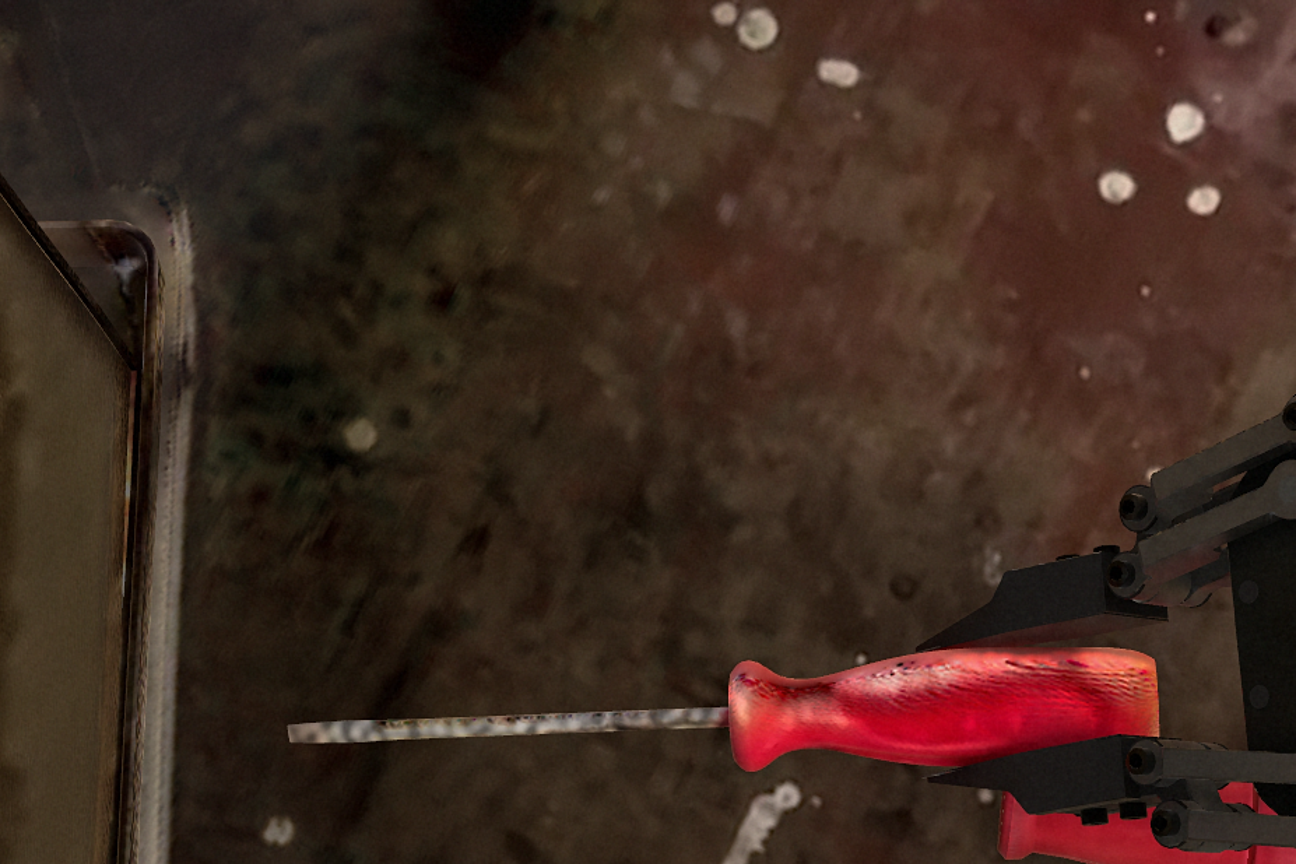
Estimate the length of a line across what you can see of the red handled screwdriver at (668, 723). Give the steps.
Physical size ≈ 17.6 cm
Edges: (336, 742), (1157, 696)
Apparent size = √((1157 − 336)² + (742 − 696)²) = 822 px
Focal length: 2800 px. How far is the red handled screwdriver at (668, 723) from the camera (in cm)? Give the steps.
Depth = focal length × physical size / apparent size = 2800 × 17.6 / 822 = 60.0 cm
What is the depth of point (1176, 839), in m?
0.536
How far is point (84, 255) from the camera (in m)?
0.706
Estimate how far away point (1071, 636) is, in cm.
58.5
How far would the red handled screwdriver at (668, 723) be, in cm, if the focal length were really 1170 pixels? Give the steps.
Depth = focal length × physical size / apparent size = 1170 × 17.6 / 822 = 25.1 cm
